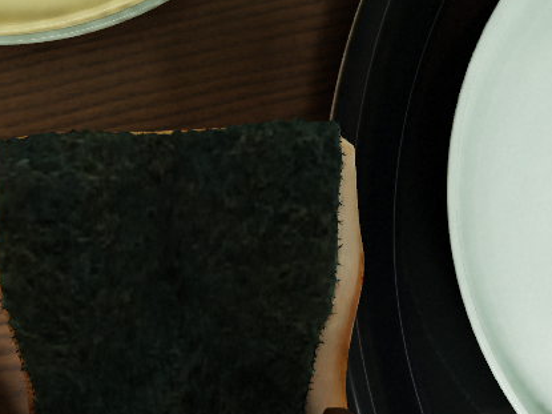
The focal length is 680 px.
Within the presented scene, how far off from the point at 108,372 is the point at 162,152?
0.030 meters

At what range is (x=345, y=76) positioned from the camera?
17.4 cm

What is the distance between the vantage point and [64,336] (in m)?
0.084

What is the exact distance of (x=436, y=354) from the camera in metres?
0.189

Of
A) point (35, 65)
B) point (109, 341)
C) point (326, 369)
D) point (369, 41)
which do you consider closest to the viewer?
point (109, 341)

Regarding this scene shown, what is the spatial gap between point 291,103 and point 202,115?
2.6 cm

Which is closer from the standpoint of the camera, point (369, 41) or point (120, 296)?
point (120, 296)

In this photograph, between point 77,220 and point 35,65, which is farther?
point 35,65

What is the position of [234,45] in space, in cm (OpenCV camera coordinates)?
(-1.2, -4.6, 19.7)

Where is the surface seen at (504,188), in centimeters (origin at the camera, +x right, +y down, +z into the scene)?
(6.1, -0.5, 18.8)

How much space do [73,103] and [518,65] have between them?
12.4 centimetres

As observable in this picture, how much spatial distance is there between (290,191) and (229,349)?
0.074 ft

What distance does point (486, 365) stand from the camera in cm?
19.0

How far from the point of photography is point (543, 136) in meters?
0.190

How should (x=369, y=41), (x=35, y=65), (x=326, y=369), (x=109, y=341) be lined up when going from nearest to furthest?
(x=109, y=341), (x=326, y=369), (x=369, y=41), (x=35, y=65)

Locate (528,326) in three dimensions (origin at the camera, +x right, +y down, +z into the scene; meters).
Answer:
(0.067, 0.032, 0.184)

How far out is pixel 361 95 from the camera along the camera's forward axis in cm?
17.3

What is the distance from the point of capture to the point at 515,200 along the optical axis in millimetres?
188

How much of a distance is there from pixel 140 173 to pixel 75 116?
111 millimetres

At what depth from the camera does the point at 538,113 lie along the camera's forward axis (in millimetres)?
190

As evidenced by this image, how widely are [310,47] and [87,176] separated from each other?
121 millimetres

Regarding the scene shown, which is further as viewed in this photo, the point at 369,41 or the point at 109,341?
the point at 369,41

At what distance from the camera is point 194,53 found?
0.646 ft
